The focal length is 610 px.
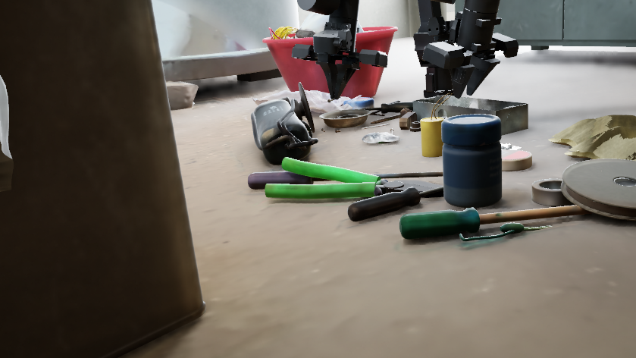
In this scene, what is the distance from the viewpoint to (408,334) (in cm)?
43.2

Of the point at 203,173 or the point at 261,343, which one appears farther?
the point at 203,173

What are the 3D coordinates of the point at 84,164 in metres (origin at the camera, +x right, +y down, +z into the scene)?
(-0.155, -0.010, 0.411)

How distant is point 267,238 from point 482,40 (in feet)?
1.86

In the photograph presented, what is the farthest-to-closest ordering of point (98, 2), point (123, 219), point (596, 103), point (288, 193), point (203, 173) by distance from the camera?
point (596, 103) → point (203, 173) → point (288, 193) → point (123, 219) → point (98, 2)

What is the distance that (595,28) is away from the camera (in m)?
1.68

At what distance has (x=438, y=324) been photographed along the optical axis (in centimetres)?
44.2

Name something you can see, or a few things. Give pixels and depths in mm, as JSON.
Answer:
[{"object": "green handled screwdriver", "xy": [470, 216], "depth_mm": 596}, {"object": "green handled pliers", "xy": [357, 182], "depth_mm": 769}, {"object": "dark blue container", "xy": [460, 171], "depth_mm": 664}, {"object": "black angle grinder", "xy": [283, 122], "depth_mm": 945}, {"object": "large grey disc", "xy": [603, 195], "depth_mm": 601}, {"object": "pale yellow cloth", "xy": [634, 138], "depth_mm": 766}]

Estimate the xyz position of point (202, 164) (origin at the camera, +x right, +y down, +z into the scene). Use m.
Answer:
(-0.191, -0.024, 1.018)

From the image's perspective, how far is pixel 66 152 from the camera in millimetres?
401

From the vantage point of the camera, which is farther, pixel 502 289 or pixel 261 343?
pixel 502 289

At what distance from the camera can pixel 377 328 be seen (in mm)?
446

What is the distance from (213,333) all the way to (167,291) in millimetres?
47

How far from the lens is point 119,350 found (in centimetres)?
44.4

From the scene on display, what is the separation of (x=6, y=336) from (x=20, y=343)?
11 millimetres

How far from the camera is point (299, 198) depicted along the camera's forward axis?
30.14 inches

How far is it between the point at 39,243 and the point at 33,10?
145 mm

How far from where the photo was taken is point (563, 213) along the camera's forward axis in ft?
2.00
